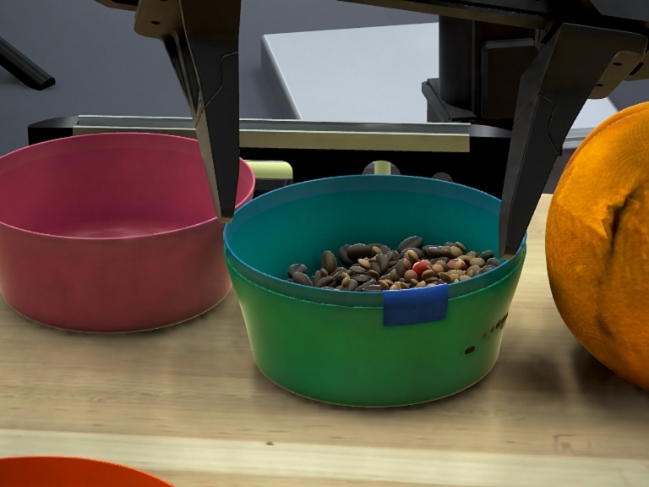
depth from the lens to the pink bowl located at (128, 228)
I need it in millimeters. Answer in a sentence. The camera is separated from the pink bowl located at (128, 228) by 1164 millimeters.
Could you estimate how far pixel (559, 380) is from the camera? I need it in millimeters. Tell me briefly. The photo places pixel (559, 380) at a depth of 1037 millimeters.
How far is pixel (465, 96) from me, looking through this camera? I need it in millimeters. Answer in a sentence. In this image, the depth of pixel (465, 96) is roughly 1356 millimeters.
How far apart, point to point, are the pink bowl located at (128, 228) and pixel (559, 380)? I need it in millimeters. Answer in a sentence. The Euclidean distance from the pink bowl located at (128, 228) to pixel (559, 380) measures 227 millimeters.
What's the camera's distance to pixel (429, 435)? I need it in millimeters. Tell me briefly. Pixel (429, 435) lies at roughly 995 millimeters from the camera.
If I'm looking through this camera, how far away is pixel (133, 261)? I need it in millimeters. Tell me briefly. The z-distance from the camera to pixel (133, 261) is 1058 millimeters.
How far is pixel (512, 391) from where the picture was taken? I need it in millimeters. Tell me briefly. Looking through the camera, pixel (512, 391) is about 1028 millimeters away.
